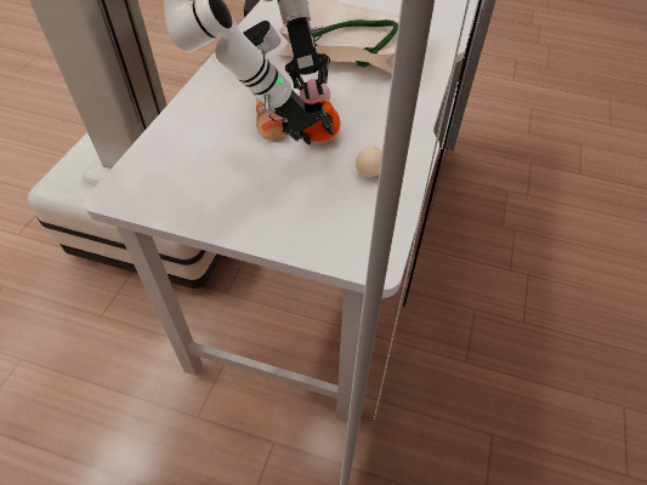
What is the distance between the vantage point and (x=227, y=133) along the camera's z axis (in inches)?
42.79

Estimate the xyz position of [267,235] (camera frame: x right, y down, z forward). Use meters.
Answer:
(-0.098, -0.012, 0.911)

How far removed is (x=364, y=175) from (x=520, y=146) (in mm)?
1471

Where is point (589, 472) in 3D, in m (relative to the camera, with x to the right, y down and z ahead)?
(0.715, 0.619, 1.353)

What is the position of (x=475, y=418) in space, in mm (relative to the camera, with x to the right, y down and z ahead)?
(432, 503, 1448)

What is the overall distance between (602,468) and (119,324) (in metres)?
1.466

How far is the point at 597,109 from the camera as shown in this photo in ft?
7.806

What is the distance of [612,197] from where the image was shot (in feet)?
6.602

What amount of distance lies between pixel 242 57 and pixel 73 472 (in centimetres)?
117.2

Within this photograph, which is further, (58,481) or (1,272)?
(1,272)

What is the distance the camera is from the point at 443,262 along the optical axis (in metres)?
1.802

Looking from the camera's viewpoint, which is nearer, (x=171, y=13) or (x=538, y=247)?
(x=171, y=13)

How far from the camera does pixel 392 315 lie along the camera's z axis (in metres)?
1.664

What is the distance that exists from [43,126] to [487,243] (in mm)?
1905

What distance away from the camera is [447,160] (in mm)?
2143

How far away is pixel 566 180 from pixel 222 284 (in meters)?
1.431

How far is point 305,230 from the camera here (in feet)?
3.013

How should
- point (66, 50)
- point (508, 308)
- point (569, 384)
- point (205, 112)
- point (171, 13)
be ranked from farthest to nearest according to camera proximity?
point (508, 308), point (569, 384), point (66, 50), point (205, 112), point (171, 13)

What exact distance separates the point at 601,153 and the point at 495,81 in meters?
0.636

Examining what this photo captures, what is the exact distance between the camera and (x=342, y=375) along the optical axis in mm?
1220

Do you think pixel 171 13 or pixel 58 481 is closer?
pixel 171 13

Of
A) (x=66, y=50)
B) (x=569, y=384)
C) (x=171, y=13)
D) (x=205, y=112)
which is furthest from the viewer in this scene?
(x=569, y=384)

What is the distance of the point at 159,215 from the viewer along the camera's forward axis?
94.1 centimetres
